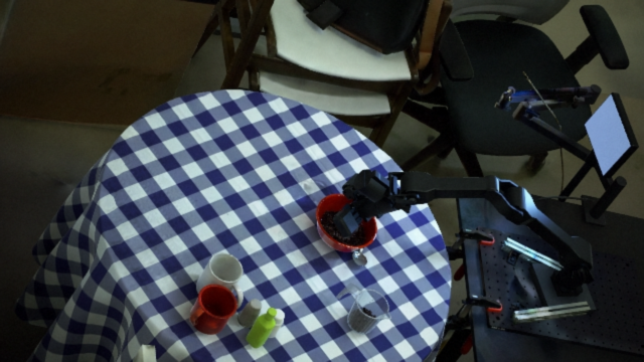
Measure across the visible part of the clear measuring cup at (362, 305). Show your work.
True span: about 11.7 cm
Endpoints: (349, 283), (375, 325)
Apparent span = sqrt((375 - 349)^2 + (325 - 283)^2) = 49 px
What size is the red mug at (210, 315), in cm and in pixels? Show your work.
True span: about 11.7 cm
Endpoints: (202, 332), (225, 286)
Apparent span = sqrt((225 - 202)^2 + (332 - 286)^2) = 51 px
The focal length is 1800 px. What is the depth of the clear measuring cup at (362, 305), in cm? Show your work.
Distance = focal length * true span / apparent span = 1800 * 11.7 / 49 = 429.8 cm
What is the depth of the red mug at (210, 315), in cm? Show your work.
Distance = focal length * true span / apparent span = 1800 * 11.7 / 51 = 412.9 cm
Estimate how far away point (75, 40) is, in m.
5.04
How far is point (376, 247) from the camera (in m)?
4.47
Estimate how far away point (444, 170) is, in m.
5.79
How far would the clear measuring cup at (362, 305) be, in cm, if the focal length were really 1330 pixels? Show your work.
Distance = focal length * true span / apparent span = 1330 * 11.7 / 49 = 317.6 cm
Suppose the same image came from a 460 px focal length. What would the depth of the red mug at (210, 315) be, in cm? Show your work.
Distance = focal length * true span / apparent span = 460 * 11.7 / 51 = 105.5 cm
